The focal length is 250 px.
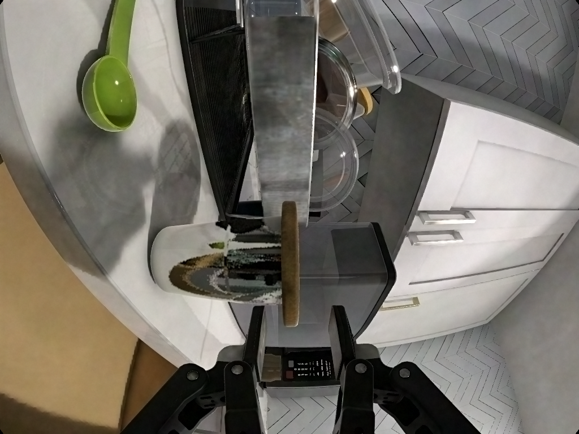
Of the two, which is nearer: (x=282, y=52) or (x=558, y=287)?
(x=282, y=52)

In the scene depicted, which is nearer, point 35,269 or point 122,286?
point 122,286

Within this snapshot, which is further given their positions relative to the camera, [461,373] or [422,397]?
[461,373]

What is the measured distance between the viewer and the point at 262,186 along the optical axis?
0.296m

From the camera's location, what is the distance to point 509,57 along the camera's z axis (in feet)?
1.530

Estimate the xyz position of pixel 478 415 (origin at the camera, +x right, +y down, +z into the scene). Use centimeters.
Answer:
(93.4, 98.1, 68.1)

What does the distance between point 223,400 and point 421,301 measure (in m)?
0.872

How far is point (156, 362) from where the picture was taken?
376 millimetres

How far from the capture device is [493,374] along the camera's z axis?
2.686ft

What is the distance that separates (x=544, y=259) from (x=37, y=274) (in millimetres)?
1520

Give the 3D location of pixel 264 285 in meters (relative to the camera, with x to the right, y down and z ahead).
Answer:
(-0.016, 0.043, 0.152)

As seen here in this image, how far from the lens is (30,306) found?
165mm

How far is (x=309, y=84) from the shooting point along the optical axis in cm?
20.6

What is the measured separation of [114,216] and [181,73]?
0.517 feet

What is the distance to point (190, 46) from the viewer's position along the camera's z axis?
190mm

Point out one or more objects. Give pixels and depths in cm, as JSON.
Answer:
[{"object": "brown lid", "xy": [291, 308], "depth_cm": 14.6}, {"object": "cabinet door", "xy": [494, 166], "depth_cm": 39.8}, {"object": "dish rack", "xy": [286, 43], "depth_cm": 17.6}, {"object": "cup", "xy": [202, 261], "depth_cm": 15.2}, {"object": "green measuring spoon", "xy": [118, 108], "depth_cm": 10.7}]

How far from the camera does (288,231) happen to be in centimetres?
15.0

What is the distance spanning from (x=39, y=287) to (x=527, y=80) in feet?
4.452
